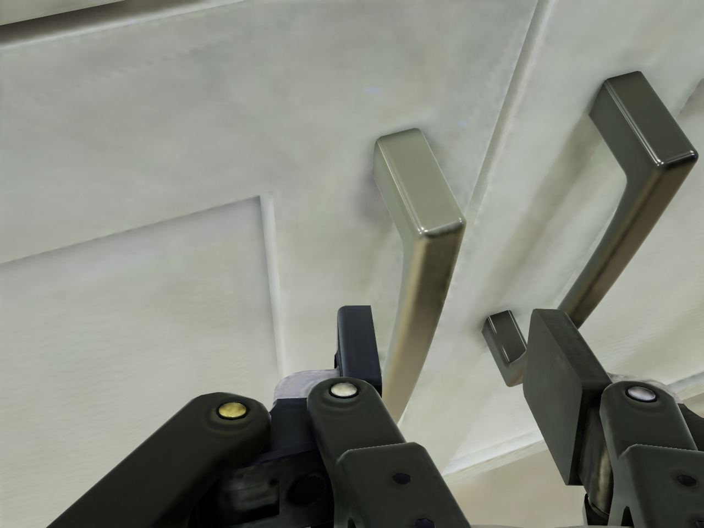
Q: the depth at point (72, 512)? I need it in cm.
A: approx. 9.2 cm
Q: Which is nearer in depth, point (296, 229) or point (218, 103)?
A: point (218, 103)
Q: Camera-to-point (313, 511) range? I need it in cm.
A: approx. 12.2 cm
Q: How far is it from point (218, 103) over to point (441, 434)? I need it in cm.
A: approx. 36.7 cm
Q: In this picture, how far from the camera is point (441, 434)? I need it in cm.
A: approx. 47.4 cm
